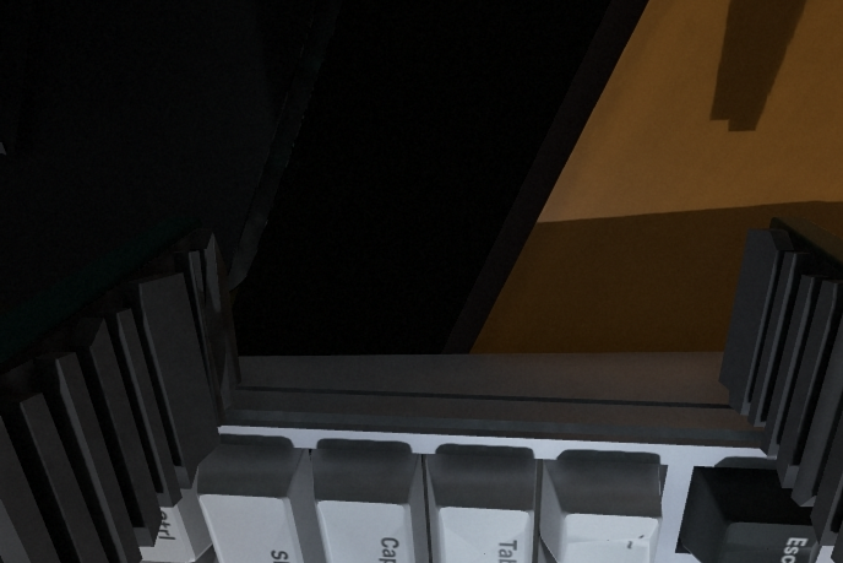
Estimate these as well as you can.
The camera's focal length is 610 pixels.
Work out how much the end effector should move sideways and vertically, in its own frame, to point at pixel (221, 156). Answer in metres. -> Aligning the claw with pixel (221, 156) in the end effector's frame takes 0.199 m to the left and 0.065 m down.
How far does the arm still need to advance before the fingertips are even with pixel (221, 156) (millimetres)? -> Pixel (221, 156): 397 mm.
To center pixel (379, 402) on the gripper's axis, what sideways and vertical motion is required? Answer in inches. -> In gripper coordinates, pointing the fingers straight at pixel (379, 402) calls for a shift of 0.7 in to the left and 0.9 in down.
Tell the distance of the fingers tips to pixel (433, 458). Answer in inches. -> Pixel (433, 458) is 1.3 in away.
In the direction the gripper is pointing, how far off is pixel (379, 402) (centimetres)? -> Still 1.1 cm.
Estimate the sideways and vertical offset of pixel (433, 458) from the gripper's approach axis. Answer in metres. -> Move 0.008 m to the left and 0.030 m down.
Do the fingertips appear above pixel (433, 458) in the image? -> Yes.
